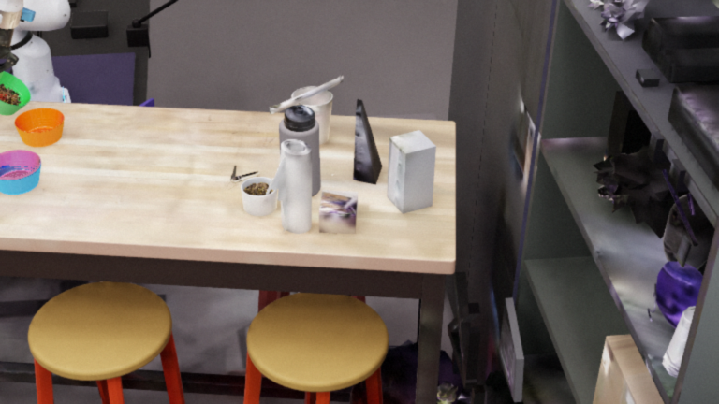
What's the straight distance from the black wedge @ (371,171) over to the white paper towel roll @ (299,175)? 0.9 ft
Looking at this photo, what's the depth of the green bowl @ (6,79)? 8.8 ft
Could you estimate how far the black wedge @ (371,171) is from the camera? 8.4 ft
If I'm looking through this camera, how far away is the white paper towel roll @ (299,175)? 7.6 ft
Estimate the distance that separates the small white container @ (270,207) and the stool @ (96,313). 1.8 ft
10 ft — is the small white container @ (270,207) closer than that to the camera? Yes
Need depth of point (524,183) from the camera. 8.6 ft
